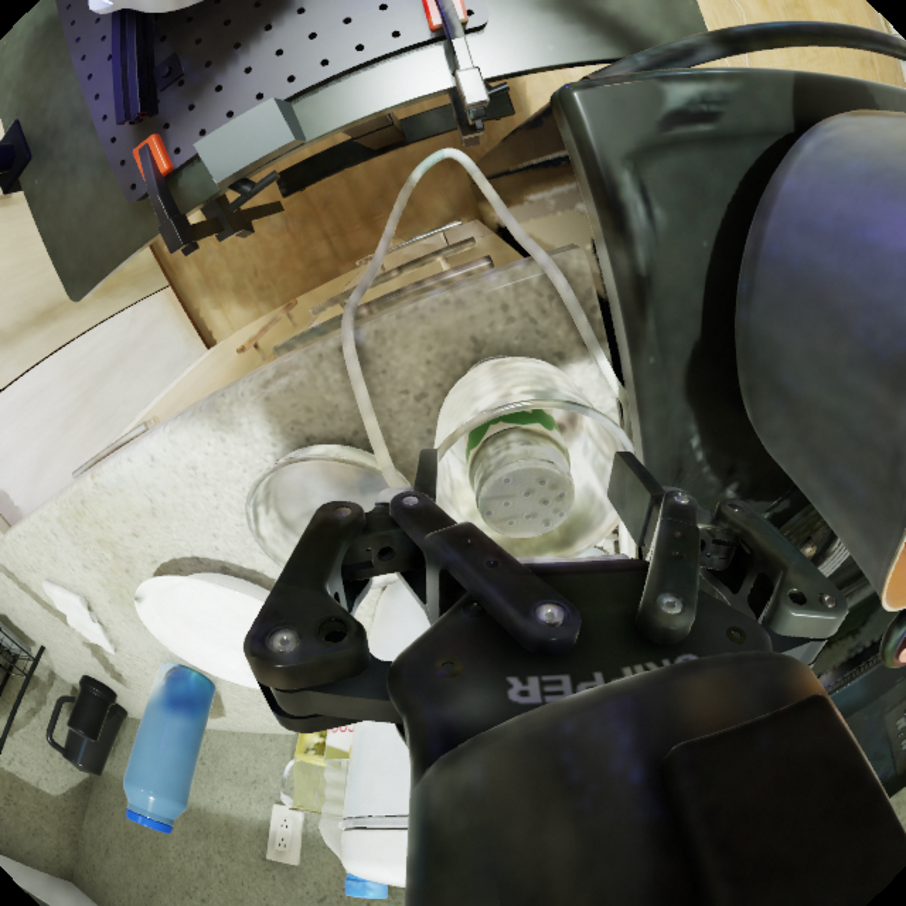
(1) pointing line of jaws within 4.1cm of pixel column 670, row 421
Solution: No
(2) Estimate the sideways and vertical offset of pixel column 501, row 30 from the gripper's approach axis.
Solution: You'd move 0.4cm to the right and 26.3cm up.
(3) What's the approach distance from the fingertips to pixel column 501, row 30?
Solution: Roughly 13.2cm ahead of the tips.
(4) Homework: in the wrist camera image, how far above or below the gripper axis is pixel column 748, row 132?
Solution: I'd say 16.3cm up.
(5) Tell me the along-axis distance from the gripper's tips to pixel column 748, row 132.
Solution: Approximately 2.1cm.
